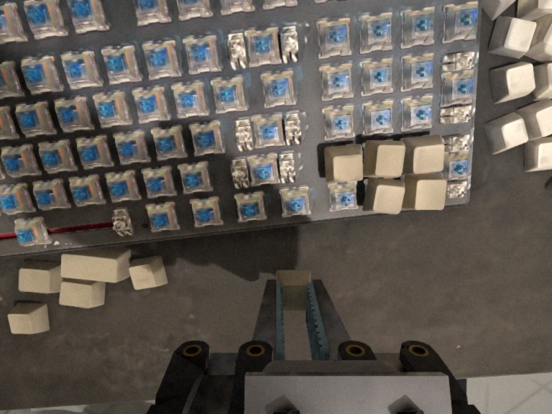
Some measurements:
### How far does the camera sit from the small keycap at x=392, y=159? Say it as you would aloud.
Six inches.

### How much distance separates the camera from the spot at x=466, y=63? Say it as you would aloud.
Six inches.

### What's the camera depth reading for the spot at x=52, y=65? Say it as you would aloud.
Six inches.

